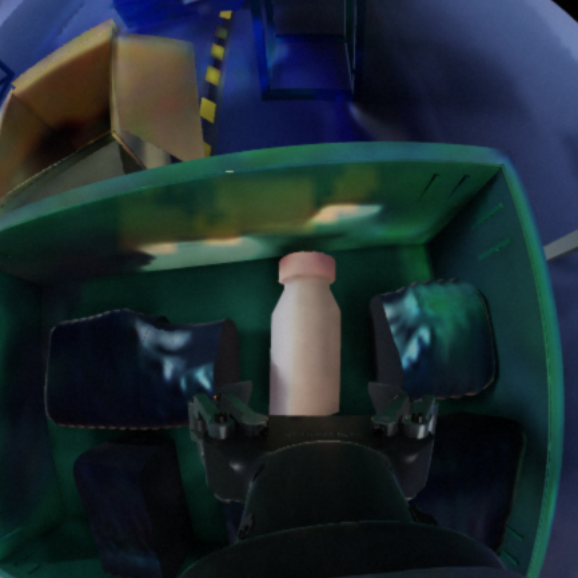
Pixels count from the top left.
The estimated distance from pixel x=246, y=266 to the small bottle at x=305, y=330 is 12.9 cm.
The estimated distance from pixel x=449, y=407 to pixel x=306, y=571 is 37.2 cm.
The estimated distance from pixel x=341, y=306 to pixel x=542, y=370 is 22.7 cm.
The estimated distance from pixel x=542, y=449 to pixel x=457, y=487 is 7.9 cm.
